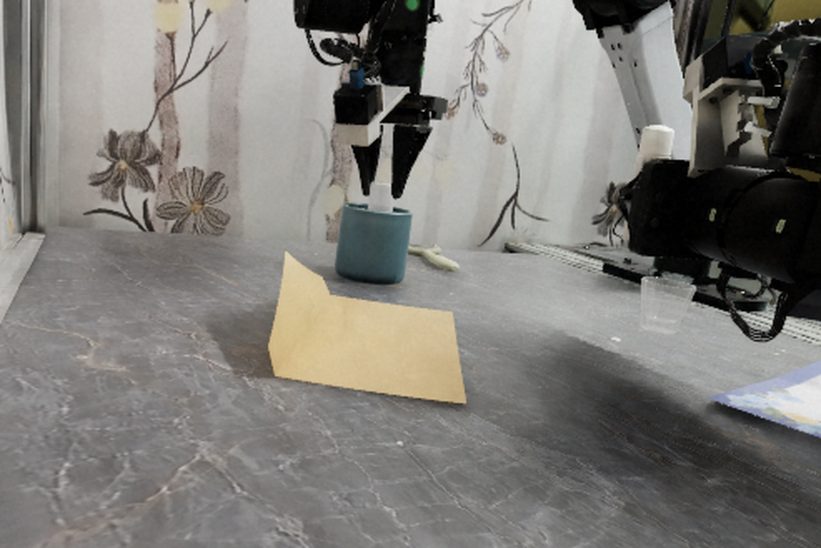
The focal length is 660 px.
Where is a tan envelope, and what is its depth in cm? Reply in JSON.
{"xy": [397, 333], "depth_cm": 49.2}
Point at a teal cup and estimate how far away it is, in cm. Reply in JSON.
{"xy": [385, 245], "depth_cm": 65.4}
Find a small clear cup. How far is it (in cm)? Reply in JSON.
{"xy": [658, 315], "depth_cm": 59.2}
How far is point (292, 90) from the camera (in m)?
0.932
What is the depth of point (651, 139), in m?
0.524
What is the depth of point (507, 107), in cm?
105.3
